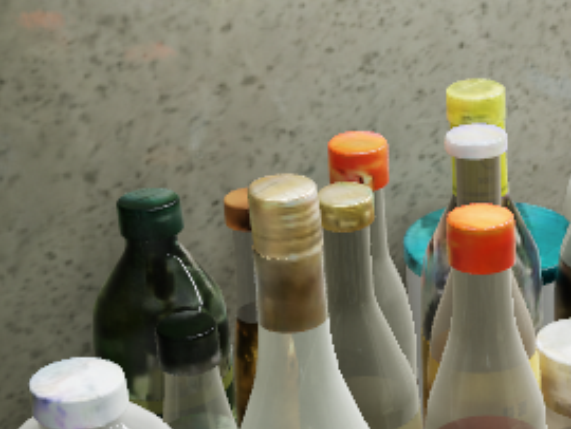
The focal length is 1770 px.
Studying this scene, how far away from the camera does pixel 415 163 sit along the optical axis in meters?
1.035

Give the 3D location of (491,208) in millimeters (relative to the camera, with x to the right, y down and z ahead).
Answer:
(92, -3, 790)

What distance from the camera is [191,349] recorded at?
2.704 feet

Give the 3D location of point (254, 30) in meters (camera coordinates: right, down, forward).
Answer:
(-0.016, -0.097, 0.943)

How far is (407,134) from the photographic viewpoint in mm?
1025

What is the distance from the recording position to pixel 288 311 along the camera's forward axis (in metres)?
0.741

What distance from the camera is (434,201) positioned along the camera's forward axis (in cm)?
105.3

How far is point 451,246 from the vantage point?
0.782 m

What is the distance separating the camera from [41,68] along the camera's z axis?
876mm

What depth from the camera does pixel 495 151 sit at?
830 millimetres

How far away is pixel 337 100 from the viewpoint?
0.988m

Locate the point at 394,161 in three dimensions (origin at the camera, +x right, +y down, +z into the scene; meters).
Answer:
(0.063, -0.031, 1.025)
